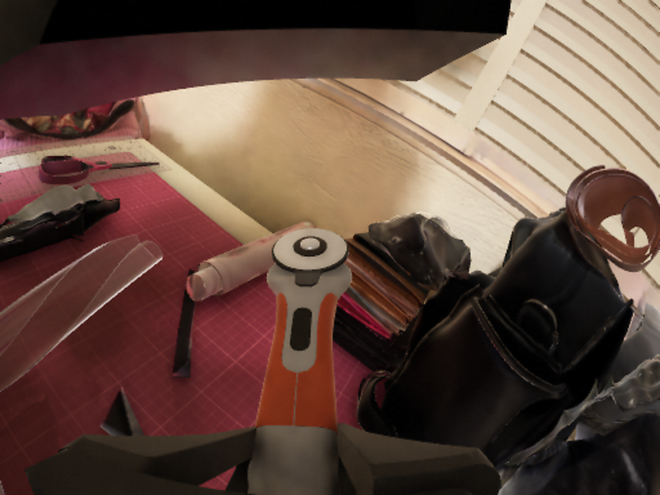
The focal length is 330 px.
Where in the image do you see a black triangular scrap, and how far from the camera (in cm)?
(120,407), 19.0 cm

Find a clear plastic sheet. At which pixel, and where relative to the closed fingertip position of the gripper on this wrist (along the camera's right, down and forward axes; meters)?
[39, 316], offset (-0.239, -0.012, 0.094)

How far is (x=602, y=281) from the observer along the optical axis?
0.164 metres

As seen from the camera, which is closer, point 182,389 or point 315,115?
point 182,389

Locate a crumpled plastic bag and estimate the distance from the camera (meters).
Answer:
(440,249), 0.305 meters

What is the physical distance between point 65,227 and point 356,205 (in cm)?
39.7

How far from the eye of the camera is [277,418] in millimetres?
103

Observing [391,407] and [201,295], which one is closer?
[391,407]

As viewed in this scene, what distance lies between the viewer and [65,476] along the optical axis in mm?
30

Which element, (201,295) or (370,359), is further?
(370,359)

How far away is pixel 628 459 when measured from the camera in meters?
0.139

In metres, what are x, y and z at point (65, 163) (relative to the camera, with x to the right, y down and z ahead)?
(-0.368, -0.117, 0.342)

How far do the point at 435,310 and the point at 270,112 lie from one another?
40.3cm

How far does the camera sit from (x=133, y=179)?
0.436m

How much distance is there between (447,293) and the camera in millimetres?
310

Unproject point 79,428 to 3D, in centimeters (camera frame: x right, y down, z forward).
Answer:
(-17.7, 12.8, 15.9)

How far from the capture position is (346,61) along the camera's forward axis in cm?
2.2

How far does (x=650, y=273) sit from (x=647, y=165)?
16.3 cm

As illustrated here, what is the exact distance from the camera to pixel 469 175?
0.420 metres

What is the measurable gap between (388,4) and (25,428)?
28.3 cm
